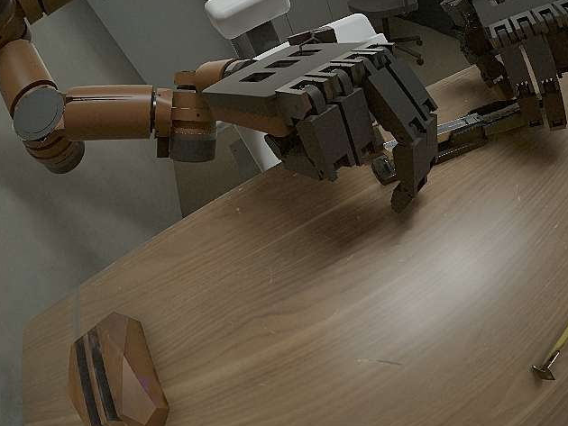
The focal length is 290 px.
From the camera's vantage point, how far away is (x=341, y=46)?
23.4 centimetres

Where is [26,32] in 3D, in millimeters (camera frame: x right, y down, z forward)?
(-538, -378, 344)

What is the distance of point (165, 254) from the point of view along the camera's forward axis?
361 millimetres

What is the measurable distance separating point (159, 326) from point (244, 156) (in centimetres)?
94.9

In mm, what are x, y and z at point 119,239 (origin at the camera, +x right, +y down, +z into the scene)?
(-606, 96, 941)

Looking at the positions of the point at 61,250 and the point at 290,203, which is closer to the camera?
the point at 290,203

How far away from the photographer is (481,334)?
191mm

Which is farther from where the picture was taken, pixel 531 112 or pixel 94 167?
pixel 94 167

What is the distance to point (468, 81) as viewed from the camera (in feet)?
1.182

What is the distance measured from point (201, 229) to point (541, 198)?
0.415 meters

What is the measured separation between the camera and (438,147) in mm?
298

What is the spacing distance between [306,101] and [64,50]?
163.2cm

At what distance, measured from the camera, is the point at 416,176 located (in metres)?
0.219

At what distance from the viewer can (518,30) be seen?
0.580 feet

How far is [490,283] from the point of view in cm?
21.2

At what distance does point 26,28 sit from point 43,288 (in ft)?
1.953

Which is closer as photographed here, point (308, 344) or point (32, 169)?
point (308, 344)
